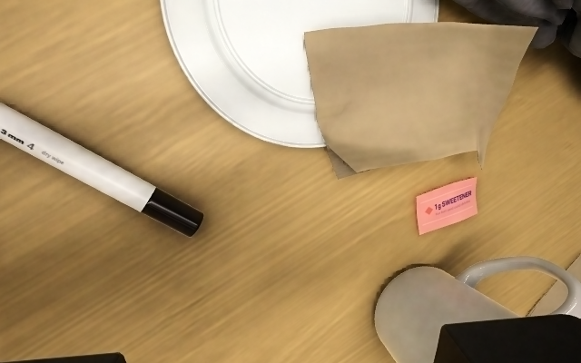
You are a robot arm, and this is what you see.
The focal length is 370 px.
**Question:** Is the pink sweetener packet at <438, 212> in front of the white black marker at <93, 167>, as seen from the camera? Answer yes or no.
**Answer:** no

**Question:** Tell me how far into the scene the surface at <515, 327> sits, measured from the camera.
**Answer:** 48 millimeters

**Question:** Quick one: depth of the brown napkin at <453, 80>?
**Answer:** 246 millimeters

**Question:** Say which is nearer to the lens: the surface at <485, 88> or the surface at <546, 78>.
**Answer:** the surface at <485, 88>

**Question:** Guess how far the surface at <113, 98> is from the lens.
**Answer:** 227 millimeters

